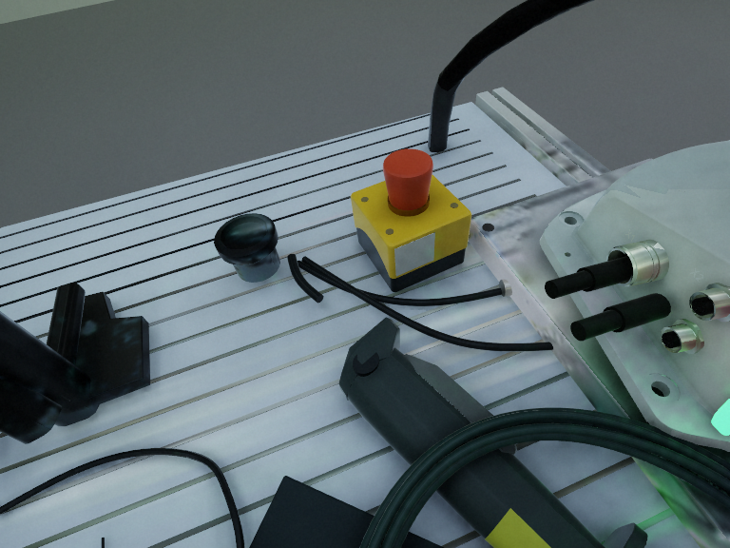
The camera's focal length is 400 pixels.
How far is the tied cable coil at x=598, y=426 from me, looking through this camera in centimeters? Format: JSON
Answer: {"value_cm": 21.2}
Relative to the camera, is the emergency stop box at x=399, y=221 farther off than the spot at x=259, y=283? Format: JSON
Answer: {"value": false}
Quick sanity check: the enabling switch at x=398, y=391 more than 11 centimeters out from the camera? Format: JSON
Answer: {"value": true}
The spot at x=364, y=405 or the spot at x=588, y=192, which one's closer? Format: JSON
Answer: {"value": "spot at x=364, y=405"}
how far between the spot at x=42, y=531 and the emergency stop box at x=399, y=221
Report lengths in centimeters. Format: JSON
Answer: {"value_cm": 30.7}
Which of these is closer to the viewer: the spot at x=380, y=511 or the spot at x=323, y=309? Format: JSON
Answer: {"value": "spot at x=380, y=511"}
In this picture, how far from the camera is the spot at x=305, y=535 in centimeters? Format: JSON
Answer: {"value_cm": 22.3}
